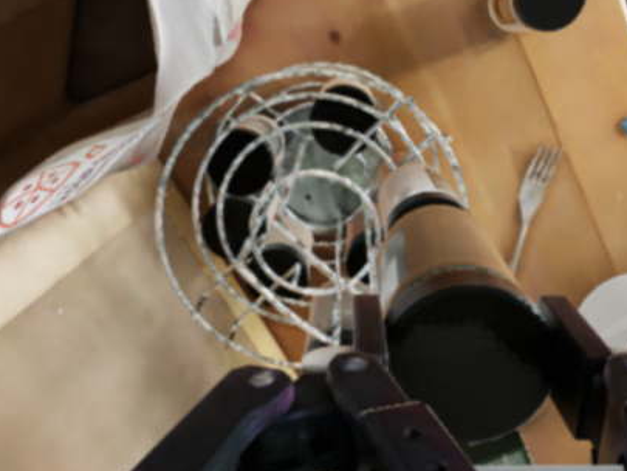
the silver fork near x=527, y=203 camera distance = 20.0 inches.
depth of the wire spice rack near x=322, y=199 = 20.1 inches.
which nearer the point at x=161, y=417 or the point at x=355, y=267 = The point at x=161, y=417.
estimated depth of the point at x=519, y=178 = 20.0 inches.
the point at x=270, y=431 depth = 4.5 inches.
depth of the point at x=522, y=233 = 20.1 inches.
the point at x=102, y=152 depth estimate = 11.4 inches.
